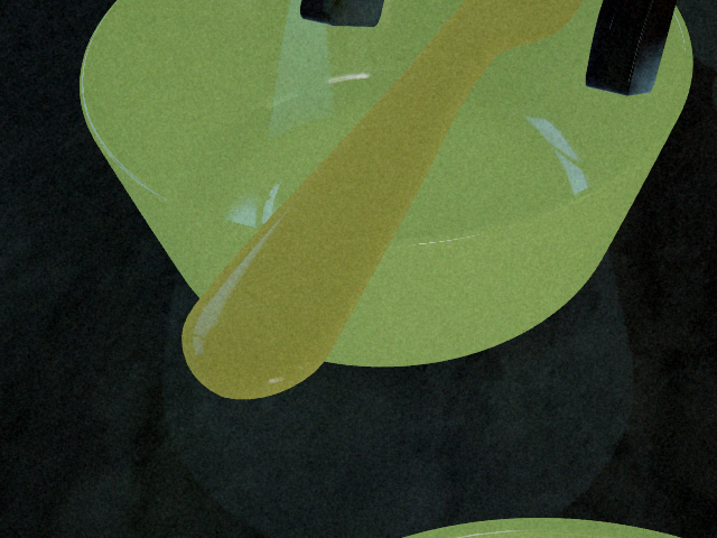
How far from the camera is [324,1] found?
206 millimetres

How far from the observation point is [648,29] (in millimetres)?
184

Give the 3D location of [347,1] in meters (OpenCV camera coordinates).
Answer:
(-0.002, -0.049, 0.210)

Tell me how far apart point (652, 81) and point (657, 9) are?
0.018 meters

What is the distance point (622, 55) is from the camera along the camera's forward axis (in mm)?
184

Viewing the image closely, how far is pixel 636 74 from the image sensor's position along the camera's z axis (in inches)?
7.39

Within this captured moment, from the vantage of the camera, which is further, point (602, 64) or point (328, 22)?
point (328, 22)

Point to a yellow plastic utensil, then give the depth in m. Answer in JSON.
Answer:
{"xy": [352, 215], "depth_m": 0.181}

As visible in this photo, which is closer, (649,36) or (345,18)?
(649,36)

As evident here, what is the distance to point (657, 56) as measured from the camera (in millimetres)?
198

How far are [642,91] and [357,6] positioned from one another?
2.18 inches

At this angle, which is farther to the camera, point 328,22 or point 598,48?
point 328,22

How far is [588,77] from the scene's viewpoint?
187 mm

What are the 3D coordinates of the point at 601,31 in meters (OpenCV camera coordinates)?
(0.039, -0.038, 0.184)

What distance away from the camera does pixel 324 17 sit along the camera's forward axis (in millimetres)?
207

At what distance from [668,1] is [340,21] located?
58 mm

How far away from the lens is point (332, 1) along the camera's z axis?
0.206 meters
